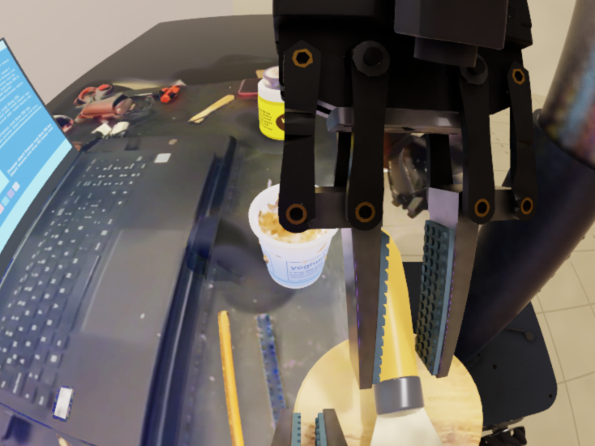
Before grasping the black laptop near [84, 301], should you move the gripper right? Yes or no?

no

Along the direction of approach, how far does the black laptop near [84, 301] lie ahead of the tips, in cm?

The gripper's remaining advance to be level with the black laptop near [84, 301] is 14.0 cm.

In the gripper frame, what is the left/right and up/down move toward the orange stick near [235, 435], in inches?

The sideways and vertical offset from the gripper's axis to the orange stick near [235, 435] is 2.0 in to the left and 2.6 in down.

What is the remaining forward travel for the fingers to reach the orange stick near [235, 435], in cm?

Only counting the approach direction, the orange stick near [235, 435] is forward of the fingertip plane by 9.1 cm.

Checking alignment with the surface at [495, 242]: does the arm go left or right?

Measured against the claw, the surface at [495, 242] lies right.

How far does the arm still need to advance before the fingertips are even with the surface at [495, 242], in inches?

Projected onto the approach axis, the distance from the fingertips to the surface at [495, 242] comes to 12.8 in.

